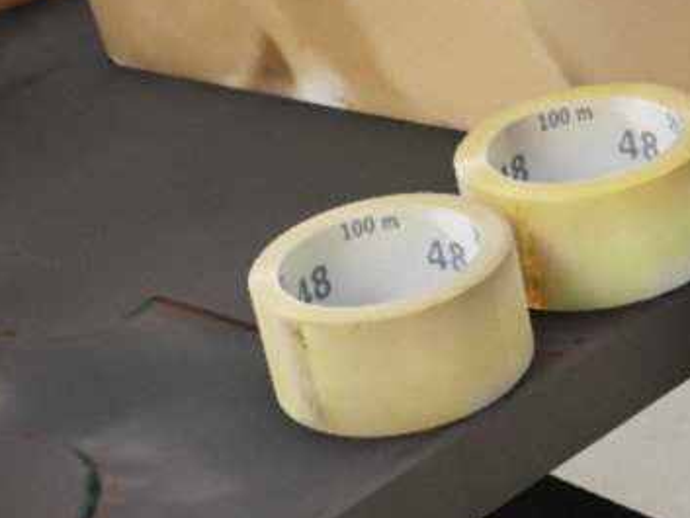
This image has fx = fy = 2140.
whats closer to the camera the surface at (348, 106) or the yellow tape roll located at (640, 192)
The yellow tape roll located at (640, 192).
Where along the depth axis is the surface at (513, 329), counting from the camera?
31.5 inches.
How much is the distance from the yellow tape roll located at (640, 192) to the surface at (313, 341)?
5.6 inches.
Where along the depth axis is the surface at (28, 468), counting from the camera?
32.6 inches.
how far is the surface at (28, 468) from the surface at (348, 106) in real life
12.6 inches.
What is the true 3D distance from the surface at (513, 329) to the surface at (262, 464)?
4.2 inches.
